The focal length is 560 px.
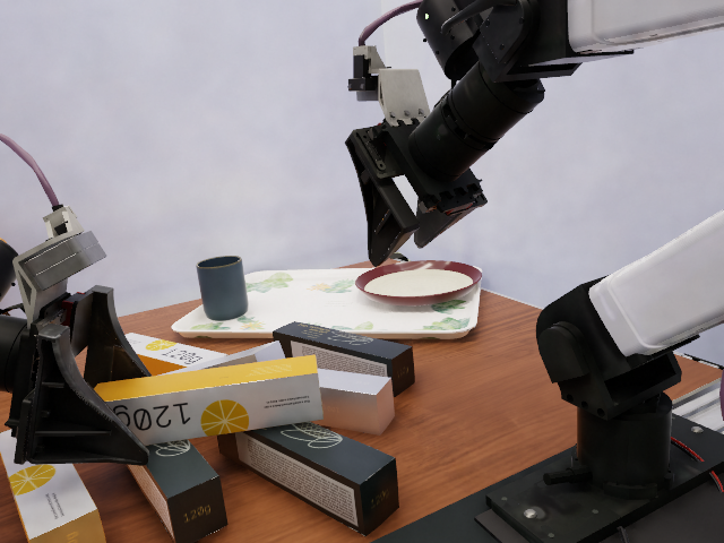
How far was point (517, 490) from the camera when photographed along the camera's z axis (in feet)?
1.33

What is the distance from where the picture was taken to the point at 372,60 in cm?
50.5

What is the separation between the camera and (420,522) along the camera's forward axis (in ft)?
1.31

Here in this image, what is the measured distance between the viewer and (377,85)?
0.51 metres

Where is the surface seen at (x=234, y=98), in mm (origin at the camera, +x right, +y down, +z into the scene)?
(-229, -311, 1010)

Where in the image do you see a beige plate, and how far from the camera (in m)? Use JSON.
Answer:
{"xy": [403, 286], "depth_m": 0.932}

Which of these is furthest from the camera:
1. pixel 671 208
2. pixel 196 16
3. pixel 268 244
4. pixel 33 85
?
pixel 268 244

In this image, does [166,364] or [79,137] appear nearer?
[166,364]

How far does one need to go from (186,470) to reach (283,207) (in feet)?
2.38

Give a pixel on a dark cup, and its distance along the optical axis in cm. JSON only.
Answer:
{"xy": [215, 277], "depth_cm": 83.7}

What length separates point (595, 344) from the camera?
37.4 cm

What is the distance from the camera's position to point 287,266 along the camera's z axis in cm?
111.8

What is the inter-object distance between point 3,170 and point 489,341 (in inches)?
30.32

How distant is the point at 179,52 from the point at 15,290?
1.557ft

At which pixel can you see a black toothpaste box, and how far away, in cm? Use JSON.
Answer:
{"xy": [179, 487], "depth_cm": 40.0}

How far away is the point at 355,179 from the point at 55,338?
83.3cm

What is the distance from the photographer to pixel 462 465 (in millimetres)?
468

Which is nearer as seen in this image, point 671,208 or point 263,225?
point 671,208

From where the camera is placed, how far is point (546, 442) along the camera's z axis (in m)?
0.49

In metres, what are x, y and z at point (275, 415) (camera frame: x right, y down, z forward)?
(-0.071, 0.119, 0.462)
